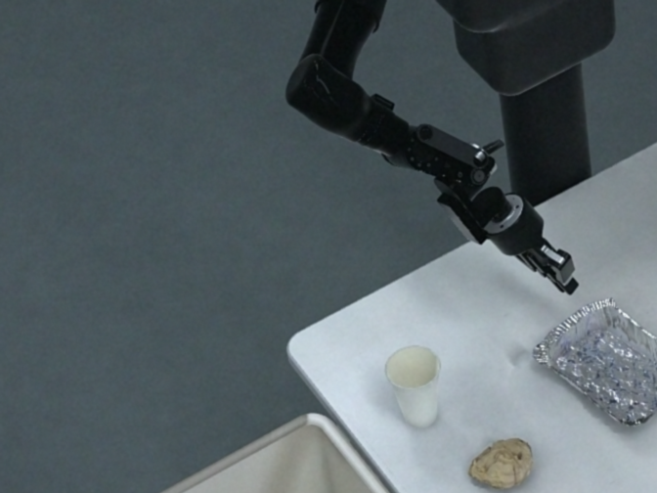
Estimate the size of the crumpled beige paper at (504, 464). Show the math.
Real size ~ 8.6 cm
Opposite edges: (483, 483), (528, 444)
Apparent size = sqrt((528 - 483)**2 + (483 - 444)**2) = 60 px
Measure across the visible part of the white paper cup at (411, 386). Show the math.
Real size ~ 6.4 cm
Opposite edges: (392, 386), (437, 386)
Apparent size = 437 - 392 = 45 px
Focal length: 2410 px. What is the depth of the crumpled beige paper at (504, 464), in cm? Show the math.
Depth = focal length * real size / apparent size = 2410 * 8.6 / 60 = 345.4 cm
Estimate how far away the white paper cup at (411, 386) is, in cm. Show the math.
Depth = focal length * real size / apparent size = 2410 * 6.4 / 45 = 342.8 cm
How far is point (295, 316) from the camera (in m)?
4.59
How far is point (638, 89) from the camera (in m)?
4.90
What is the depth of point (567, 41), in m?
3.50
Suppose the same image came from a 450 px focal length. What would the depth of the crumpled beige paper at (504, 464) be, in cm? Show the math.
Depth = focal length * real size / apparent size = 450 * 8.6 / 60 = 64.5 cm
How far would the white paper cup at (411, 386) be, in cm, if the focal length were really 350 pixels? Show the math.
Depth = focal length * real size / apparent size = 350 * 6.4 / 45 = 49.8 cm
